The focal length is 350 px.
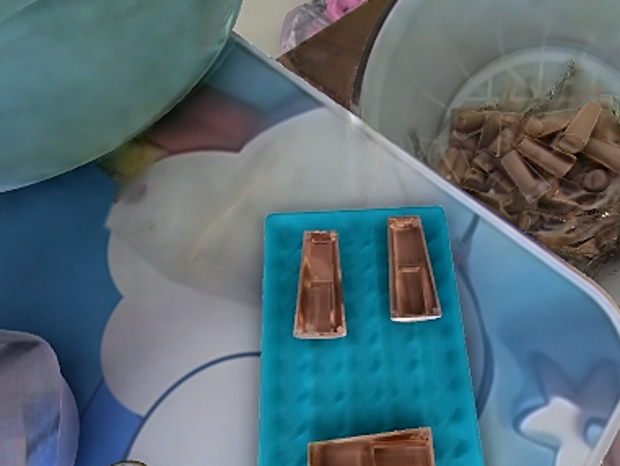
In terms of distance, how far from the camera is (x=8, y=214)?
20.6 centimetres

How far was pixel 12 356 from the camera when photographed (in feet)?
0.432

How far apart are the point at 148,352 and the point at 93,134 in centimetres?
10.3

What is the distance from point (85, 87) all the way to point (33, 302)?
107mm

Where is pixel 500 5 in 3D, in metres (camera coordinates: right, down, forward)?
(0.195, -0.225, 0.325)

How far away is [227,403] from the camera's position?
0.519 ft

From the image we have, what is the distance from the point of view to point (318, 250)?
0.544ft

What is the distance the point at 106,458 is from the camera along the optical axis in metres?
0.157

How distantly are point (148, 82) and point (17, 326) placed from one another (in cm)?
13.0

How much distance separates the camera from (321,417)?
0.146 m

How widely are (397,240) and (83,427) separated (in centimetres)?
16.1

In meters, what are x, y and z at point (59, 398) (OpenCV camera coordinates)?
(-0.088, 0.061, 0.140)

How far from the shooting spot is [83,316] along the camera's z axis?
0.181 meters

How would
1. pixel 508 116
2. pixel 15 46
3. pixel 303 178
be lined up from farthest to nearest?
pixel 508 116
pixel 303 178
pixel 15 46

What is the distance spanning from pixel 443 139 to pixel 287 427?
1.072 ft

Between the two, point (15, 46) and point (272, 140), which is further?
point (272, 140)

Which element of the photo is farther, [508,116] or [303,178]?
[508,116]

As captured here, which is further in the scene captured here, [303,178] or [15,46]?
[303,178]

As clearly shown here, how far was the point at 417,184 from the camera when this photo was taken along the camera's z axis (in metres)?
0.183

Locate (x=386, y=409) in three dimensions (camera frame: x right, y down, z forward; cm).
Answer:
(3.5, 7.5, 14.2)

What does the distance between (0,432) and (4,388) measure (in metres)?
0.013

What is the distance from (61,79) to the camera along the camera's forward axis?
0.473 ft

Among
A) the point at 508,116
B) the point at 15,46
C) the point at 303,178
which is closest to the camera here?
the point at 15,46
